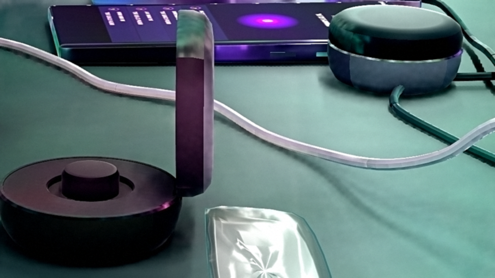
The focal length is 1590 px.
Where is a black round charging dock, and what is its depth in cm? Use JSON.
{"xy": [385, 48], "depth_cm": 62.4}
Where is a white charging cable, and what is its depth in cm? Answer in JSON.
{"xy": [245, 123], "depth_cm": 58.2}
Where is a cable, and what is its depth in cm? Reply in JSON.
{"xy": [399, 91], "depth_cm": 62.6}
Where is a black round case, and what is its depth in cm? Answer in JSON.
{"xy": [133, 215], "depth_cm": 45.3}
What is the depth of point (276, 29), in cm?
69.1
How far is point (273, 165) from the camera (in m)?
0.549
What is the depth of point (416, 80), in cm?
62.9
